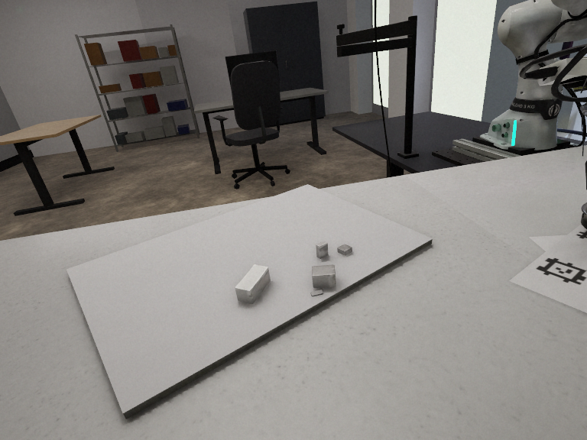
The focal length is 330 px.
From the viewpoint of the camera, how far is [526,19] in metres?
0.861

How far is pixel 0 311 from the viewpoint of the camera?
0.416m

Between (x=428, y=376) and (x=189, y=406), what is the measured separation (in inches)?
7.66

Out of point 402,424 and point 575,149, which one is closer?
point 402,424

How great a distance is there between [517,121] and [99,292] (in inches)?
44.54

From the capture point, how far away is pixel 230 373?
0.291m

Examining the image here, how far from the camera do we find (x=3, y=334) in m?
0.375

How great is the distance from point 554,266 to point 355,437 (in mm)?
297

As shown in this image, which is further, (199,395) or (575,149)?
(575,149)

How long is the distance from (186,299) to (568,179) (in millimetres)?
645

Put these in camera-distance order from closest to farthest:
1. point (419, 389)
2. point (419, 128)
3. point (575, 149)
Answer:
point (419, 389) → point (575, 149) → point (419, 128)

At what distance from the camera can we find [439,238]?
1.469 feet

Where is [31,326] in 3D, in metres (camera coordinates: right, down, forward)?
(-0.303, 0.123, 0.382)

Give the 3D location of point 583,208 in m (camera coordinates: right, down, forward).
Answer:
(0.360, -0.015, 0.410)

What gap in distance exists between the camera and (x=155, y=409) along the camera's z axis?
0.881 feet

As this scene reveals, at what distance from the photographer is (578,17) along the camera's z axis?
793 mm

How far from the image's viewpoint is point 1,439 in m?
0.260
